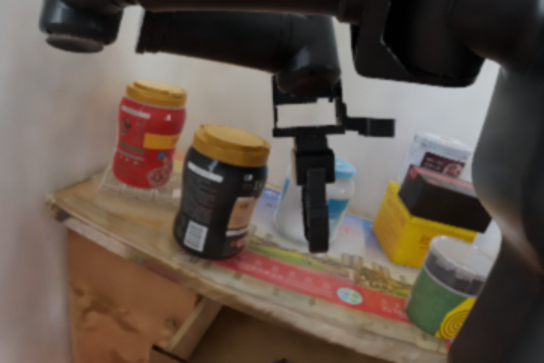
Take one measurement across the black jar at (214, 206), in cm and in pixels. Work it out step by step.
Real span ≈ 12.2 cm
Edges: (179, 197), (253, 216)
Span in pixels = sqrt((253 - 179)^2 + (216 - 197)^2) = 76 px
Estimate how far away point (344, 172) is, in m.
0.70
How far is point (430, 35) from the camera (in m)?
0.22
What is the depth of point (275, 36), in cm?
36.7
